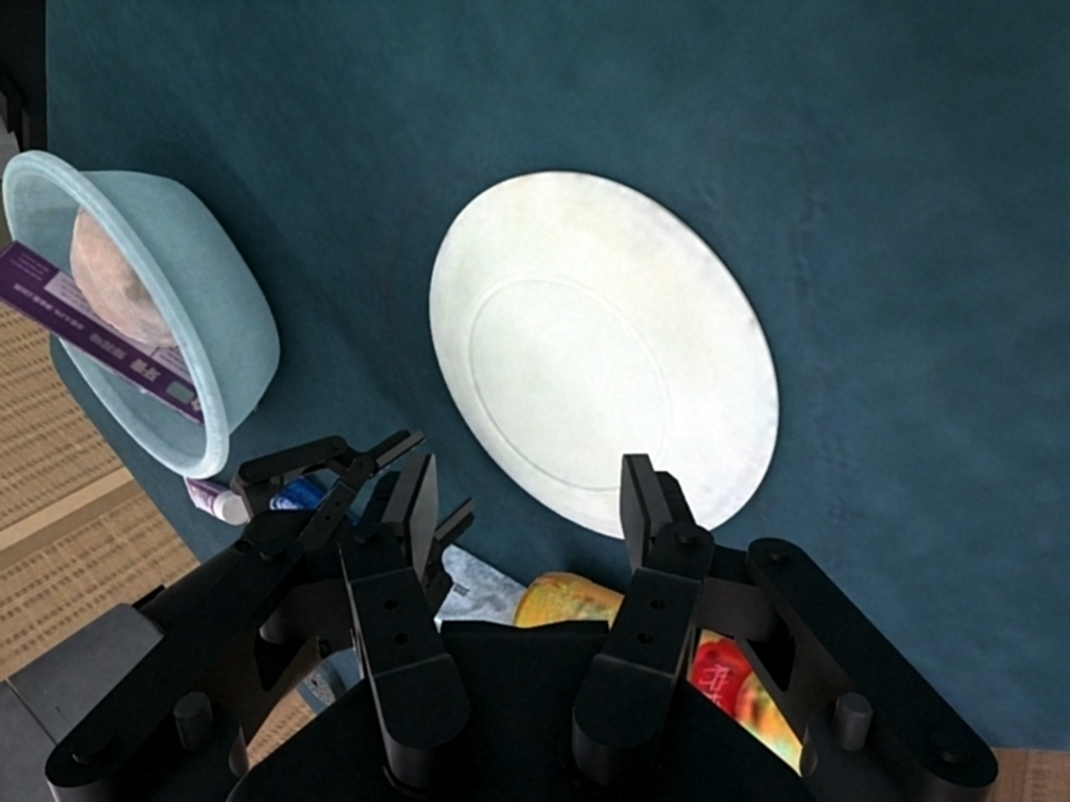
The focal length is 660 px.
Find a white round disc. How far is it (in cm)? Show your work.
Pixel: (560, 264)
Opposite edges: (481, 193), (726, 519)
Span in pixels = √((726 - 481)² + (519 - 193)²) = 408 px
True span ≈ 19.9 cm
Depth = focal length · true span / span in pixels = 660 · 19.9 / 408 = 32.2 cm
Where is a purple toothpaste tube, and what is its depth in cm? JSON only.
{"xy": [204, 488], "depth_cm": 76.0}
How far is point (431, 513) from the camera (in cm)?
18.0
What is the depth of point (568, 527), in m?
0.412
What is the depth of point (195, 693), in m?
0.105
